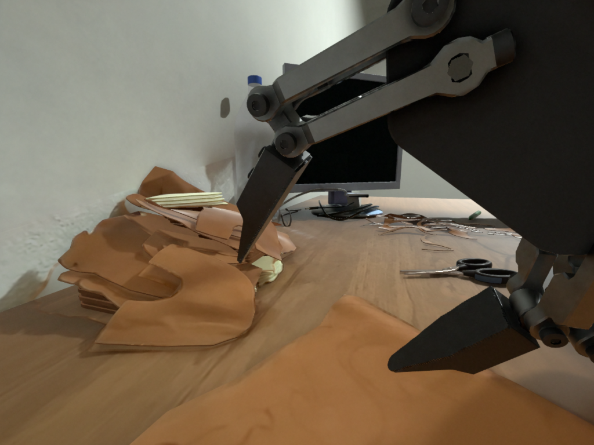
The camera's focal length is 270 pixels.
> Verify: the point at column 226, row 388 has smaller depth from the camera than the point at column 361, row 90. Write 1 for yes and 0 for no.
1
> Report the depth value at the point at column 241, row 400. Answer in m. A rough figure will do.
0.15
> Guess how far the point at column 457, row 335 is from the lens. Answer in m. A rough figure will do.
0.10
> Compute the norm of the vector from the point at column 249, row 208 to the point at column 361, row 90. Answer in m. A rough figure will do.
0.75
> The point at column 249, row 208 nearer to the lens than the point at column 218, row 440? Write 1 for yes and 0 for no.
1
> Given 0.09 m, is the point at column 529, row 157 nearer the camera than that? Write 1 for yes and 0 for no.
1
